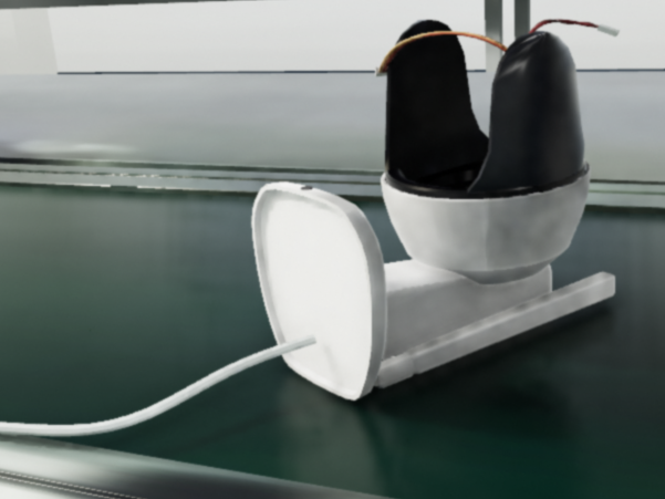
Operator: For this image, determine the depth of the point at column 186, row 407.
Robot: ~40.4 cm
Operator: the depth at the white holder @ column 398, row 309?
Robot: ~40.5 cm
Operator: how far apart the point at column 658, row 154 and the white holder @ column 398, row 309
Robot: ~35.3 cm
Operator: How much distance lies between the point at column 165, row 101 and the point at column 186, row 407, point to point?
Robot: ~64.9 cm
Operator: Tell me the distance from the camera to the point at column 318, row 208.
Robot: ~38.2 cm
